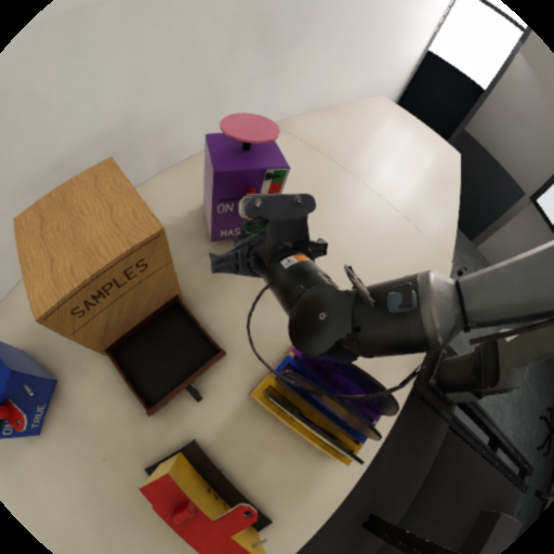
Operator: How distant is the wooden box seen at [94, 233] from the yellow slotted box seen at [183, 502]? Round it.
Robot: From the yellow slotted box seen at [183, 502] to the wooden box seen at [94, 233] it is 11 in.
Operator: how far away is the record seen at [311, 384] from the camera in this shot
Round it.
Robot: The record seen at [311, 384] appears at a camera distance of 9 in.
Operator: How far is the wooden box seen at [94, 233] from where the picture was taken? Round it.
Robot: The wooden box seen at [94, 233] lies at roughly 7 in from the camera.
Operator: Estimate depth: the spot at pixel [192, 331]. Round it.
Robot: The distance between the camera and the spot at pixel [192, 331] comes out to 13 in.
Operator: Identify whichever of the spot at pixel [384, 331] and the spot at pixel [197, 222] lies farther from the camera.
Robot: Of the spot at pixel [384, 331] and the spot at pixel [197, 222], the camera is farther from the spot at pixel [197, 222].
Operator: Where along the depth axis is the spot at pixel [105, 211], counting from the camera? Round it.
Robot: The spot at pixel [105, 211] has a depth from the camera of 8 in.
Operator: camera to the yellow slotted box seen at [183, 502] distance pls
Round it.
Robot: In this image, the depth of the yellow slotted box seen at [183, 502] is roughly 6 in.
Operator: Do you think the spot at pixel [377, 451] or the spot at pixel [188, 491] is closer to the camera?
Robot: Comparing how far the spot at pixel [377, 451] and the spot at pixel [188, 491] are from the camera, the nearer is the spot at pixel [188, 491].
